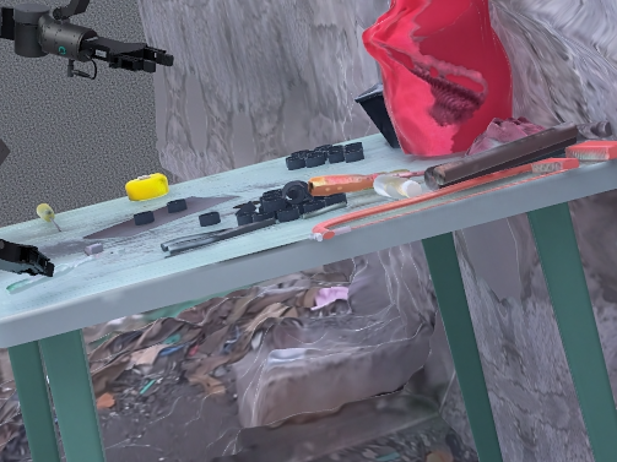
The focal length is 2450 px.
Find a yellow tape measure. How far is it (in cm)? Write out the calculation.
Location: (134, 190)
Edge pixels: (126, 192), (167, 182)
Apparent size = √((167 − 126)² + (192 − 182)²) = 42 px
Actual size ≈ 6.7 cm
Depth = focal length × actual size ÷ apparent size = 2450 × 6.7 ÷ 42 = 390.8 cm
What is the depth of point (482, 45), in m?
3.511
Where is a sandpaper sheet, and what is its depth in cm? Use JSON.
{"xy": [129, 228], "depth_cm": 357.3}
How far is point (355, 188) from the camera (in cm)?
336.3
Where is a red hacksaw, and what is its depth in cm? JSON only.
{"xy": [572, 151], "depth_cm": 323.6}
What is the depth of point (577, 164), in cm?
317.0
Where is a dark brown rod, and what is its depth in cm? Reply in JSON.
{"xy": [481, 159], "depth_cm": 319.4}
